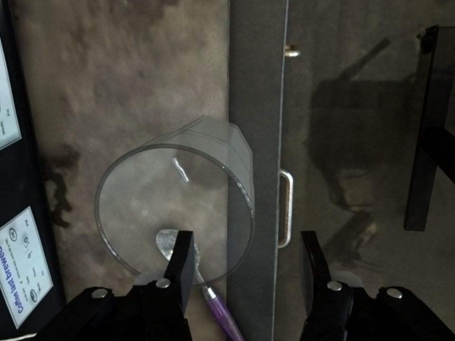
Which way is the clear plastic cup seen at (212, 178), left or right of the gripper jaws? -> left
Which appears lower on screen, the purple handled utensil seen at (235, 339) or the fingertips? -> the purple handled utensil seen at (235, 339)
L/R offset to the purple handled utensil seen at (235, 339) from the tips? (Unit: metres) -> 0.013 m left
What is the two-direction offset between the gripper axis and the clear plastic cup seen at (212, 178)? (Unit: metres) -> 0.031 m left, 0.030 m down
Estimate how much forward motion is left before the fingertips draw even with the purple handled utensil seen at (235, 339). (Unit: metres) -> 0.143 m
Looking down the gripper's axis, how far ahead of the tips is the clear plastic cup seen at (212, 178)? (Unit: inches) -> 6.0 in
